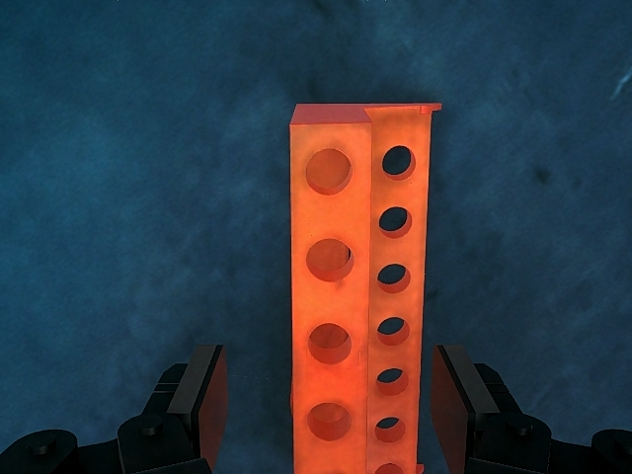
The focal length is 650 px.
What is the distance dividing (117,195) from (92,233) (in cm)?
2.1

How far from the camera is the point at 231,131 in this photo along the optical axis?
0.273 metres

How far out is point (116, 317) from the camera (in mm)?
294

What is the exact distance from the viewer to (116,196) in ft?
0.917

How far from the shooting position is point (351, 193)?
17.6cm

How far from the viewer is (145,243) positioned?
0.935 feet

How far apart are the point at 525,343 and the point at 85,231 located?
20.2 centimetres

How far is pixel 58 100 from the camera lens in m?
0.269

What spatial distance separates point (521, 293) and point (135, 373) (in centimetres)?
17.9

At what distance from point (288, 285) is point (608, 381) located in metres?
0.155

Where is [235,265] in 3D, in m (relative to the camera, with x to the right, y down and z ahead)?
(-0.035, 0.012, 0.287)

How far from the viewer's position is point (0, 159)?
10.85 inches

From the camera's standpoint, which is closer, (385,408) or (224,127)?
(385,408)

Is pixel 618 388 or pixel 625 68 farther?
pixel 618 388

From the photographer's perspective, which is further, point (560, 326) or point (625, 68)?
point (560, 326)

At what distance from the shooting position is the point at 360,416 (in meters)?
0.192

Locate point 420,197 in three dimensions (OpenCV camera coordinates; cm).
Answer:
(3.5, -1.3, 21.9)

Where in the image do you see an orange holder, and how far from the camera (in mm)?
(339, 441), 195 mm
